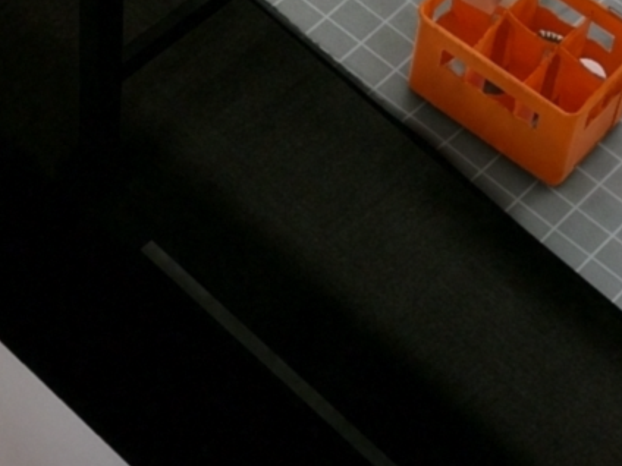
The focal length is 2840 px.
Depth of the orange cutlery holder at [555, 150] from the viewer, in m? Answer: 2.79 m
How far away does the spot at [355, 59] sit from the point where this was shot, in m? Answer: 2.91 m
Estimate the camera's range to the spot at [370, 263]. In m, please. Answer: 3.64 m
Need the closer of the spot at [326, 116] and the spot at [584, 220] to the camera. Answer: the spot at [584, 220]
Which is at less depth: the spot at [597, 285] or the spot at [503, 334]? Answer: the spot at [597, 285]
